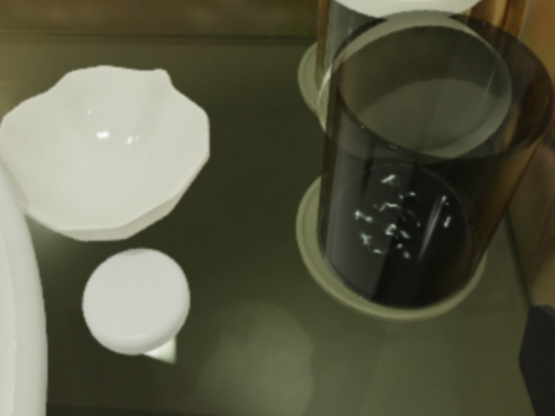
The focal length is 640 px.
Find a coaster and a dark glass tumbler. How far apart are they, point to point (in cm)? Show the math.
Coaster: pixel (324, 275), depth ≈ 27.3 cm
Dark glass tumbler: pixel (434, 77), depth ≈ 25.5 cm
Offset in the image plane ≈ 9.3 cm
Depth offset = 27.3 - 25.5 = 1.8 cm
Straight-line distance = √(offset in the image plane² + depth offset²) = √(9.3² + 1.8²) = 9.5 cm
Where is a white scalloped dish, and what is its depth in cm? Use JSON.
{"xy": [138, 126], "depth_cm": 32.0}
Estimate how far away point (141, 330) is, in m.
0.251
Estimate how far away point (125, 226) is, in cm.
25.6
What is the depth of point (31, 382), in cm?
20.3
